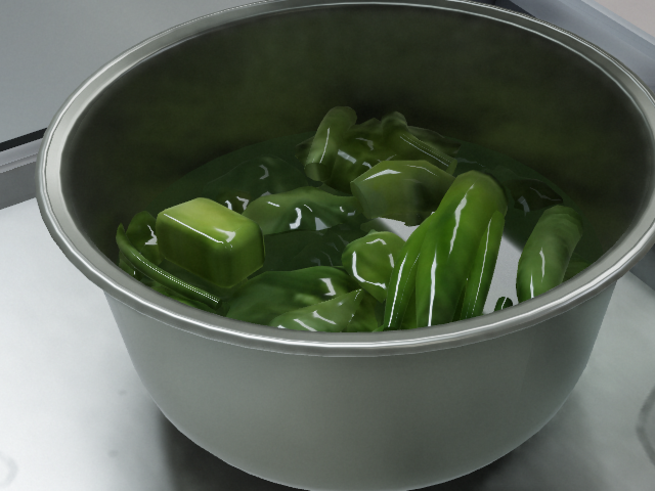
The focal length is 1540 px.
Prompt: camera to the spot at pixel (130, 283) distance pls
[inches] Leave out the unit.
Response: 14.1

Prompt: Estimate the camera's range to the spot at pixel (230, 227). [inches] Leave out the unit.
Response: 16.4

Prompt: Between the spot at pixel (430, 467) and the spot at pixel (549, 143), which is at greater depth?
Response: spot at pixel (549, 143)

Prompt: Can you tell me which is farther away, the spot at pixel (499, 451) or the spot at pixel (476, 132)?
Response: spot at pixel (476, 132)

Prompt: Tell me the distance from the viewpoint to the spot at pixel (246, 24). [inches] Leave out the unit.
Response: 18.1

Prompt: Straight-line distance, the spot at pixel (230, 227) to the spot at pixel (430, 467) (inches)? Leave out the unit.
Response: 3.4

